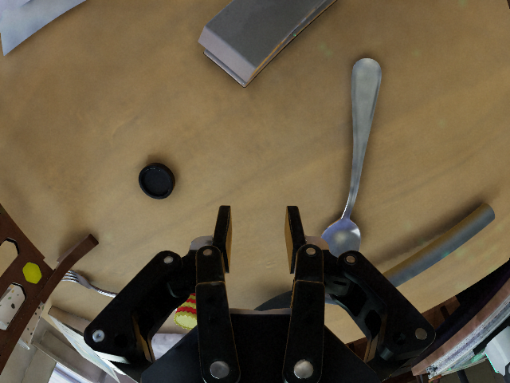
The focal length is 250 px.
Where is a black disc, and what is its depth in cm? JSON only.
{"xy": [153, 186], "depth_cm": 19.7}
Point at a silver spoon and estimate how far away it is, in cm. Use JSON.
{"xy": [339, 243], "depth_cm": 22.0}
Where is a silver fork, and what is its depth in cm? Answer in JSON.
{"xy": [84, 282], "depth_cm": 27.3}
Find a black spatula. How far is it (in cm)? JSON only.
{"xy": [467, 228], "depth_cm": 19.1}
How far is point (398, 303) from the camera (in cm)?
8.3
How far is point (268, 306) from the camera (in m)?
0.25
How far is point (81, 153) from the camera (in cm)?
18.7
